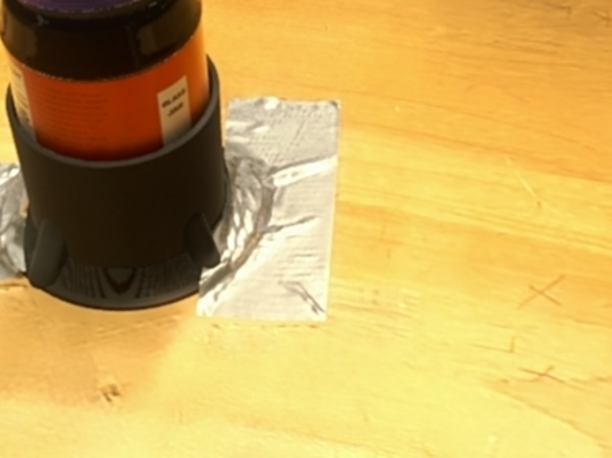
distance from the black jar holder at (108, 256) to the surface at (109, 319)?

around 2.4 cm

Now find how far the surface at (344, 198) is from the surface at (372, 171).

around 2.0 cm

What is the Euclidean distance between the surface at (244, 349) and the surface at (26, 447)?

around 8.8 cm

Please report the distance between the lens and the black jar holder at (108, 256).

around 46.6 cm

